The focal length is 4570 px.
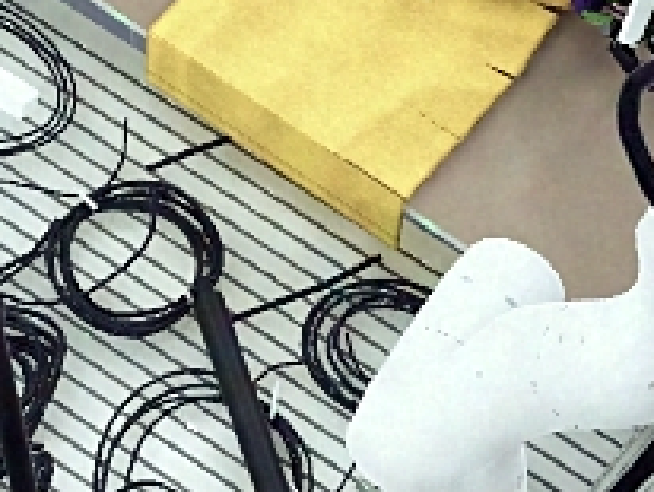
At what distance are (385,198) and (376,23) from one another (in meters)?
0.19

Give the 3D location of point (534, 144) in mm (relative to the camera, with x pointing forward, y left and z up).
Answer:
(4431, -201, 98)

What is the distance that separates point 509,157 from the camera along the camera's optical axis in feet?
14.52

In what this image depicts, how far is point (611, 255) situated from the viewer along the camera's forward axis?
4.37 metres

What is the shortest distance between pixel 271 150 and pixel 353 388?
0.26 meters

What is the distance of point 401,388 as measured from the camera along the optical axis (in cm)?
397.8

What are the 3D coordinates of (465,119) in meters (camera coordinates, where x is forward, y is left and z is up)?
(4.443, -0.134, 0.123)

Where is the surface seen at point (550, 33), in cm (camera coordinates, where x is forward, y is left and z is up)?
(449.4, -22.0, 20.9)

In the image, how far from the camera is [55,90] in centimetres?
464.2

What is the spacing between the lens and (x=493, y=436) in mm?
3950

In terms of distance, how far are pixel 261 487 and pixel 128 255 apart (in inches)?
12.56

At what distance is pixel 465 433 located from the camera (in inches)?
155.56

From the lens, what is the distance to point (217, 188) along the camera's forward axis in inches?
180.24

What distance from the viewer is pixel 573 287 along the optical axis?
14.270ft

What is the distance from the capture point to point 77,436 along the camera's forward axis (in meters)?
4.44
